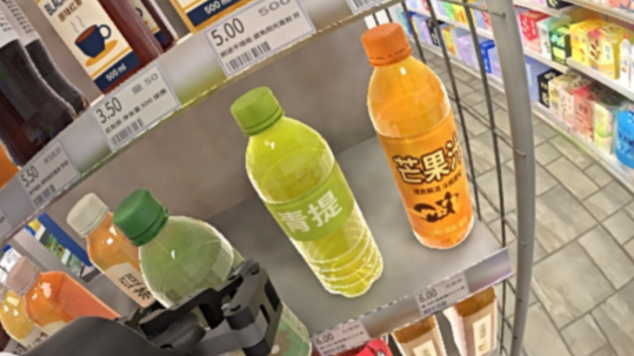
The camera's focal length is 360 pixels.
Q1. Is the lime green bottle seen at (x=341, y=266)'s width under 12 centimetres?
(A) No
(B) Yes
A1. (B) Yes

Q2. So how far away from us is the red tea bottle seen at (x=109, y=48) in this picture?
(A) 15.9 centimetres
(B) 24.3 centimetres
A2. (B) 24.3 centimetres

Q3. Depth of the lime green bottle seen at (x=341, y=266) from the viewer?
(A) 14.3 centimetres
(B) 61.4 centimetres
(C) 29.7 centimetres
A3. (C) 29.7 centimetres

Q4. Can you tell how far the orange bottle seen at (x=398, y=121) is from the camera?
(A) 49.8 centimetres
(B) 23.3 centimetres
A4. (B) 23.3 centimetres

